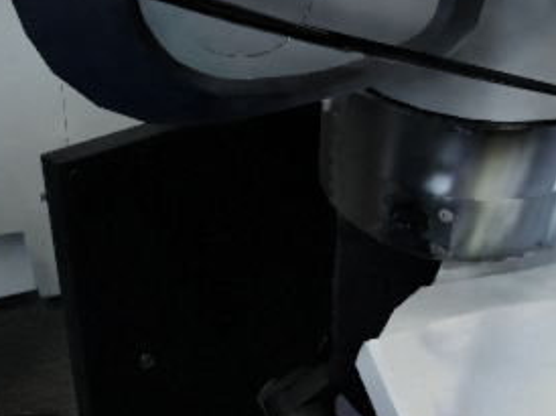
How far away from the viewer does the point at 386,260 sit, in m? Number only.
0.297

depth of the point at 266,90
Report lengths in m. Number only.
0.207

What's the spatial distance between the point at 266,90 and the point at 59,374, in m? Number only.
1.562

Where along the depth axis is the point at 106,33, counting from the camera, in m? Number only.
0.196

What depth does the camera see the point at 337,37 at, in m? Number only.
0.195

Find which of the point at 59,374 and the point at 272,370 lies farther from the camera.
point at 59,374

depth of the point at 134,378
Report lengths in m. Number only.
0.517

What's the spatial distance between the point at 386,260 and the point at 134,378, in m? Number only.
0.260

